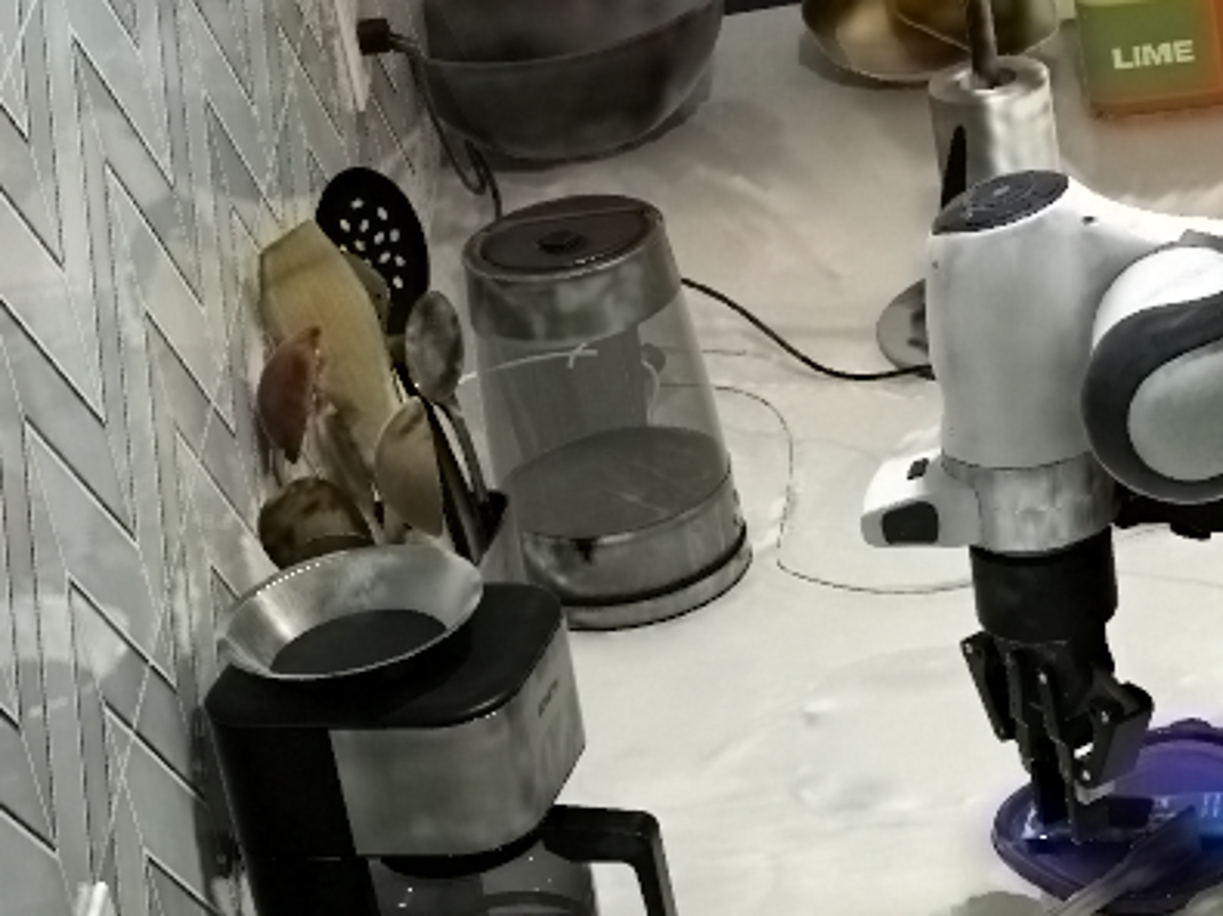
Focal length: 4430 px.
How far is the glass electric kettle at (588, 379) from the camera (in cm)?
275.1
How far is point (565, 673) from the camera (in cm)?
226.8
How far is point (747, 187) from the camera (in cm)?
336.2
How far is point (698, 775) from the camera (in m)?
2.61
